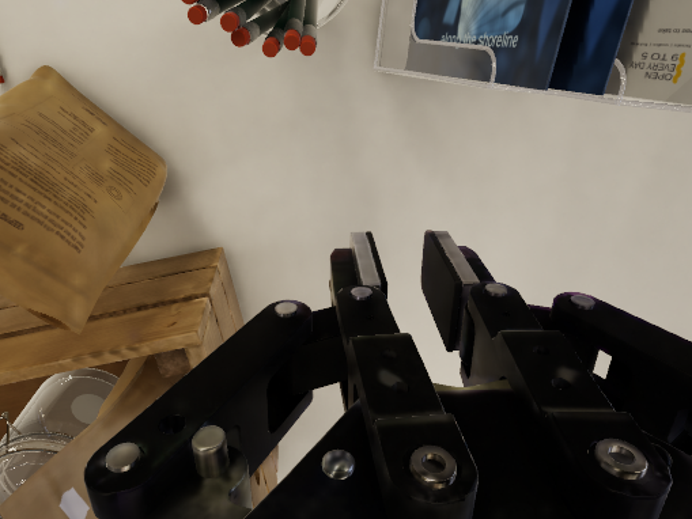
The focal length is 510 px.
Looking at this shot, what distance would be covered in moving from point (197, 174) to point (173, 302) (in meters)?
0.111

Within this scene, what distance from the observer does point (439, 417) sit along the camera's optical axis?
0.076 meters

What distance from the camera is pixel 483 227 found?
1.441 ft

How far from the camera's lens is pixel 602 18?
0.225 metres

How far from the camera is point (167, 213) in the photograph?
1.325 ft

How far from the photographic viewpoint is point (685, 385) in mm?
99

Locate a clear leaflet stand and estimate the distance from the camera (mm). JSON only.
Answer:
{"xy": [392, 44], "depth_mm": 350}

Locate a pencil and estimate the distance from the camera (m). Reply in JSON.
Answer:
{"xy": [310, 18], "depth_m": 0.221}

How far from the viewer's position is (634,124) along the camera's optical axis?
1.375 feet

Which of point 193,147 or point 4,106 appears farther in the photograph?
point 193,147

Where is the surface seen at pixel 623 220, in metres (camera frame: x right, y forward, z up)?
(0.239, 0.451, 0.034)

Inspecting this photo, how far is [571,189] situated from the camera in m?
0.435

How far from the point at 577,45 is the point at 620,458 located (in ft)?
0.716

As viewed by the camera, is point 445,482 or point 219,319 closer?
point 445,482

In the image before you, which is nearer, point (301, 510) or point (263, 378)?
point (301, 510)

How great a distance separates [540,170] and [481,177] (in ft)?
0.160

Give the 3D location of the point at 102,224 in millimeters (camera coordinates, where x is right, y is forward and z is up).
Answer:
(-137, 279, 20)

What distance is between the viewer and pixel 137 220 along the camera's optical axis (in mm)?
323

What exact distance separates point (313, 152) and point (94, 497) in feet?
1.136
